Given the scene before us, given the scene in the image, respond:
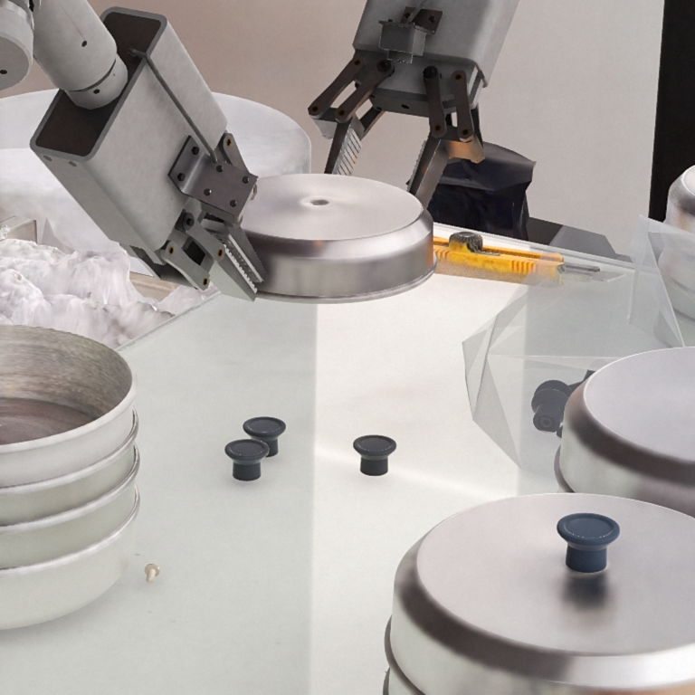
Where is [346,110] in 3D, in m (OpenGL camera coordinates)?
(-0.001, 0.161, -1.531)

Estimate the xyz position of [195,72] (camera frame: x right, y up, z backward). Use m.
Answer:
(-0.084, 0.152, -1.247)

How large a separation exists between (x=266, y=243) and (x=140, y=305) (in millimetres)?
180

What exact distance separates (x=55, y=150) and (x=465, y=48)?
16.16 inches

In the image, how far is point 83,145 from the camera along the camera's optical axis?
1.190 meters

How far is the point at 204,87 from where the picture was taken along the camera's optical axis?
1.258 m

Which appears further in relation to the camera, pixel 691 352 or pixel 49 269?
pixel 49 269

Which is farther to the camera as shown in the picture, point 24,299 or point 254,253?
point 24,299

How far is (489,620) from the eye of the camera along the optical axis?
84.4cm

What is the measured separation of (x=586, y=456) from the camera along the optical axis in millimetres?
984

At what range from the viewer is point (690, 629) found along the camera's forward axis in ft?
2.757

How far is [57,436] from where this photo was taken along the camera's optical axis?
1.053 meters

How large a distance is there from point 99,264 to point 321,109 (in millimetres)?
190

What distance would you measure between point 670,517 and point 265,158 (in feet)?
5.395

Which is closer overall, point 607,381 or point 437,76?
point 607,381

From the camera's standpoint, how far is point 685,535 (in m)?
0.912

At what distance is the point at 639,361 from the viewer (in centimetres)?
105.1
